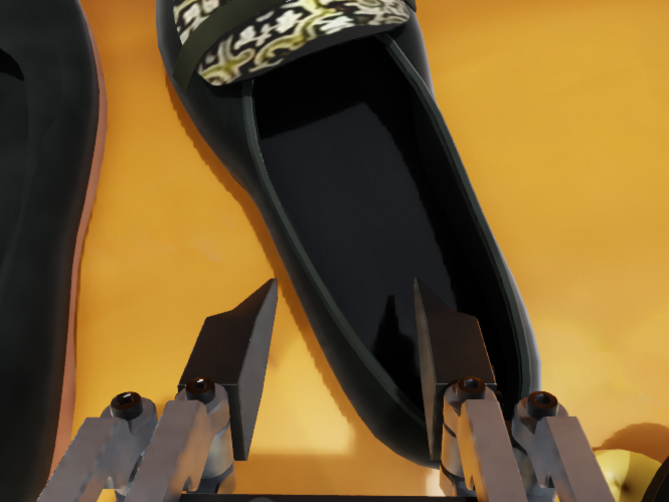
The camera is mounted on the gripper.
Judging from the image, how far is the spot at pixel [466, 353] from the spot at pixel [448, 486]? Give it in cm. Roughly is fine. 3
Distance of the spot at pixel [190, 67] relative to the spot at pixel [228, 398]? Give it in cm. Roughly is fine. 12
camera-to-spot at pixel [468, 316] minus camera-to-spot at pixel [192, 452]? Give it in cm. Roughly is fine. 4
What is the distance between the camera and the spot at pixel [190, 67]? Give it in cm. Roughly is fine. 21
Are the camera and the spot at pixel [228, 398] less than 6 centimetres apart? no
